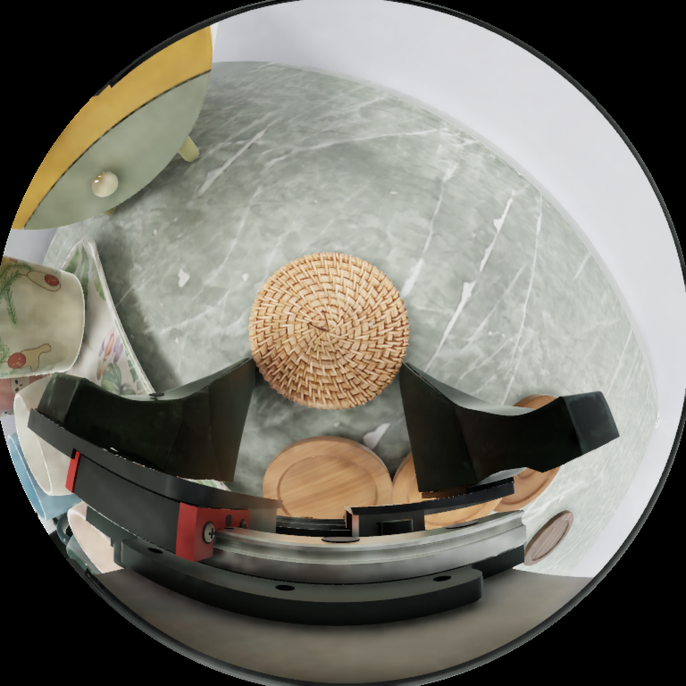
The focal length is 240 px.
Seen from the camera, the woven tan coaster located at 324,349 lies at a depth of 14 cm.
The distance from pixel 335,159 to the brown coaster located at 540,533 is 44 cm.
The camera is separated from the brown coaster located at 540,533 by 15 cm.
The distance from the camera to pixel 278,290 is 14 cm.
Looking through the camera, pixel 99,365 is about 14 cm away.
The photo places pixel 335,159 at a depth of 15 cm.
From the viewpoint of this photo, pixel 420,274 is 15 cm away.
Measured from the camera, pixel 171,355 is 15 cm away.
